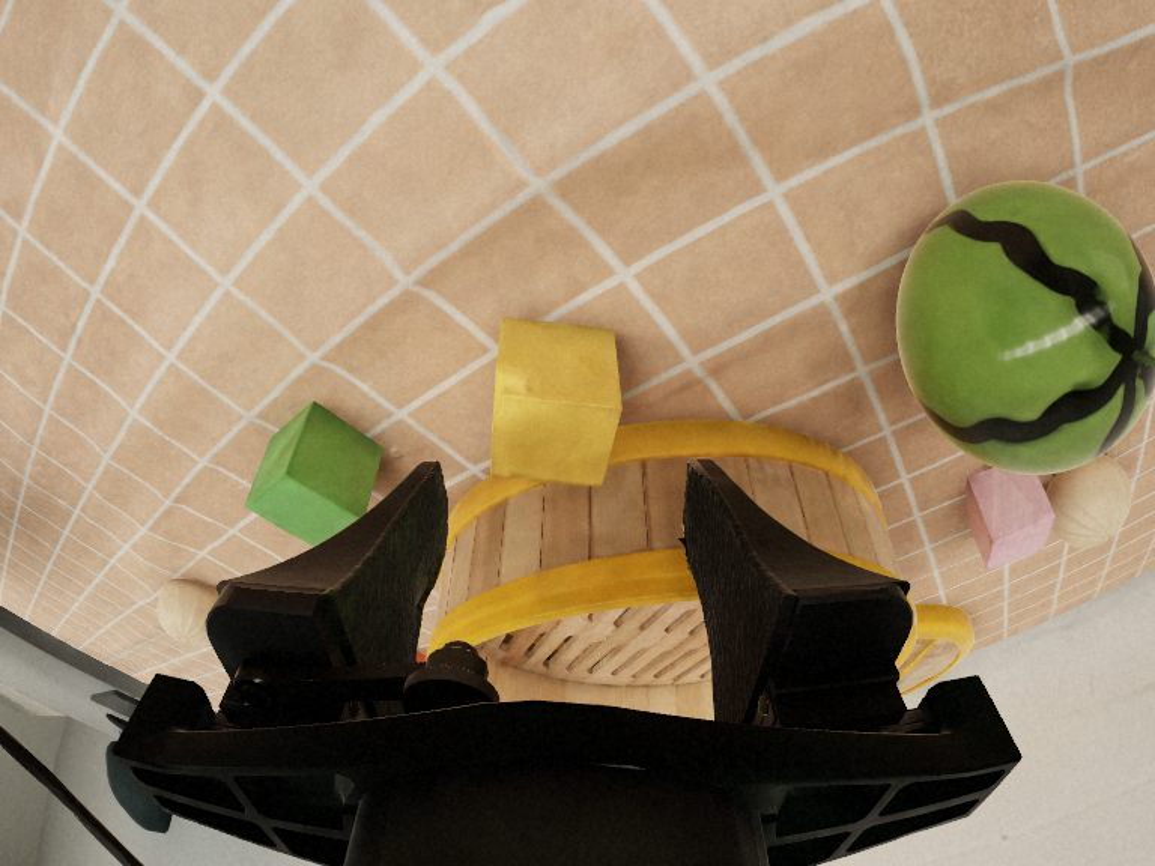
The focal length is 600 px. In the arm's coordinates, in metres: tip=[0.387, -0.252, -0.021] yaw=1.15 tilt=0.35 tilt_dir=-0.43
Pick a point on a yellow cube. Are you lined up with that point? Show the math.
Yellow cube: at (542, 441)
Going straight down, the gripper lands at: (566, 439)
Offset right in the image ≈ -0.006 m
Offset up in the image ≈ -0.001 m
Image right, in the arm's axes = (cos(yaw), sin(yaw)) = (cos(1.15), sin(1.15)) = (0.408, 0.913)
Image up, in the arm's axes = (-sin(yaw), cos(yaw)) = (-0.913, 0.408)
Move = offset right × image right + offset up × image up = -0.006 × (0.408, 0.913) + (-0.001) × (-0.913, 0.408) = (-0.002, -0.006) m
Target = tip + move = (0.387, -0.252) + (-0.002, -0.006) = (0.385, -0.258) m
Length of the move = √((-0.002)² + (-0.006)²) = 0.006 m
Lined up (within 0.02 m)? 0.006 < 0.02, so yes
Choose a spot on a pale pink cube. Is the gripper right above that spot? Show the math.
Pale pink cube: at (1026, 520)
Going straight down, the gripper lands at: (566, 439)
Offset right in the image ≈ 0.202 m
Offset up in the image ≈ -0.059 m
Image right, in the arm's axes = (cos(yaw), sin(yaw)) = (cos(1.15), sin(1.15)) = (0.408, 0.913)
Image up, in the arm's axes = (-sin(yaw), cos(yaw)) = (-0.913, 0.408)
Move = offset right × image right + offset up × image up = 0.202 × (0.408, 0.913) + (-0.059) × (-0.913, 0.408) = (0.136, 0.160) m
Target = tip + move = (0.387, -0.252) + (0.136, 0.160) = (0.523, -0.092) m
Length of the move = √(0.136² + 0.160²) = 0.210 m
Lined up (within 0.02 m)? 0.210 ≥ 0.02, so no
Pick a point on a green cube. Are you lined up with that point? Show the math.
Green cube: at (318, 466)
Going straight down, the gripper lands at: (566, 439)
Offset right in the image ≈ -0.086 m
Offset up in the image ≈ -0.026 m
Image right, in the arm's axes = (cos(yaw), sin(yaw)) = (cos(1.15), sin(1.15)) = (0.408, 0.913)
Image up, in the arm's axes = (-sin(yaw), cos(yaw)) = (-0.913, 0.408)
Move = offset right × image right + offset up × image up = -0.086 × (0.408, 0.913) + (-0.026) × (-0.913, 0.408) = (-0.011, -0.089) m
Target = tip + move = (0.387, -0.252) + (-0.011, -0.089) = (0.376, -0.341) m
Length of the move = √((-0.011)² + (-0.089)²) = 0.090 m
Lined up (within 0.02 m)? 0.090 ≥ 0.02, so no
